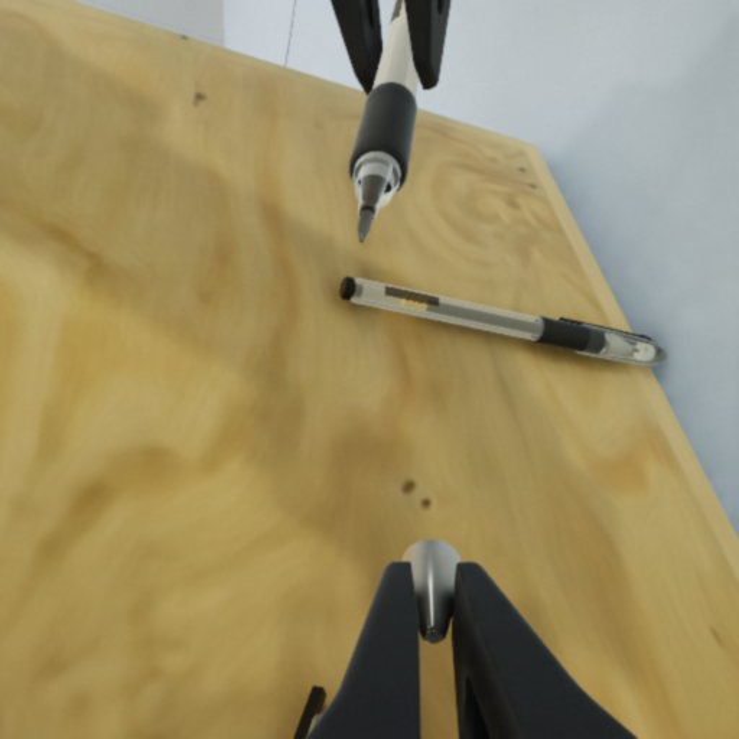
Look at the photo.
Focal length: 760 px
Let me know the depth of point x=328, y=221. Answer in a sentence.
I'd estimate 12.5 inches.
How far off is the clear pen located at x=452, y=312 from whoever took this picture? Tell me briefly.
About 11.5 inches.
Give the depth of point x=517, y=410 relative to the camera. Answer in a sentence.
I'd estimate 11.1 inches.
Depth reading at point x=231, y=539? Tell me briefly.
7.9 inches.
Please tell me the depth of point x=179, y=413 as seen from the camera. Tell me briefly.
About 8.7 inches from the camera.
Estimate how far from the lens point x=647, y=477 is. Answer in a sentence.
It's 11.2 inches away.
I want to know how far point x=181, y=487 is from the clear pen located at x=452, y=312. Tell me briefly.
Roughly 5.2 inches in a straight line.
How far into the scene is point x=181, y=487, counting from the camera? Tell me briefly.
Depth: 8.1 inches.
